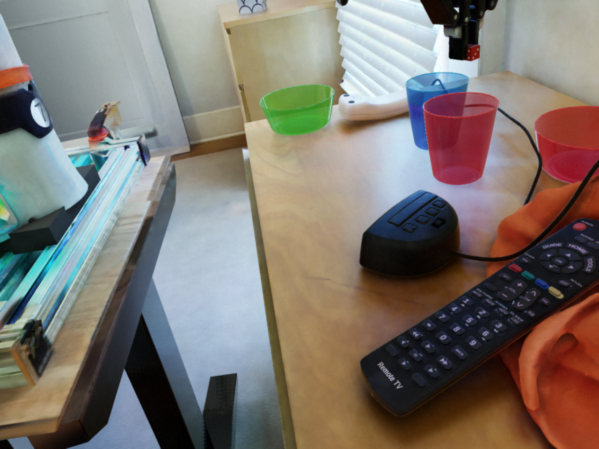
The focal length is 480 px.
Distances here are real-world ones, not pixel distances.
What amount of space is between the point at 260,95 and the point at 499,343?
186.8cm

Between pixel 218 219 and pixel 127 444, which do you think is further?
pixel 218 219

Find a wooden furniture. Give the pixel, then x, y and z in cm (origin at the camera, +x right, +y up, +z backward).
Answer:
(231,52), at (-27.3, 69.6, -193.3)

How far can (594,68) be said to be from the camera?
67.9 centimetres

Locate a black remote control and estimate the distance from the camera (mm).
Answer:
[417,355], 311 mm

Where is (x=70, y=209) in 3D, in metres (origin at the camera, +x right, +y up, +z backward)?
(-0.278, 0.018, -0.583)

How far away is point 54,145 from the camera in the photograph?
566 mm

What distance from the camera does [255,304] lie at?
5.217ft

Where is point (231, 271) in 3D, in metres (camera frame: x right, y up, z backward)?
(-0.252, -0.174, -1.770)

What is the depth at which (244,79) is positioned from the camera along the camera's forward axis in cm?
199.4

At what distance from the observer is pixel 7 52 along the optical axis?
1.666 feet

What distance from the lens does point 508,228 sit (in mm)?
415

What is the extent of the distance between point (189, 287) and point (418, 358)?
4.919 ft

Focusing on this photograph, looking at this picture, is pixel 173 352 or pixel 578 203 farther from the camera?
pixel 173 352

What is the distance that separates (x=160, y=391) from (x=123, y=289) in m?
0.250

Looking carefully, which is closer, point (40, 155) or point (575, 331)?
point (575, 331)

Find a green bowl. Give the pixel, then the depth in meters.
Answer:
(279, 107), 0.802 meters

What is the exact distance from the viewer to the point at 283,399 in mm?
383

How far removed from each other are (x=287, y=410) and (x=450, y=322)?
0.145 meters

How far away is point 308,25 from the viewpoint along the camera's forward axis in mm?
1939

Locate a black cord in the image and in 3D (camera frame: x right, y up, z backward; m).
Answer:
[531, 191], at (0.238, 0.034, -0.490)
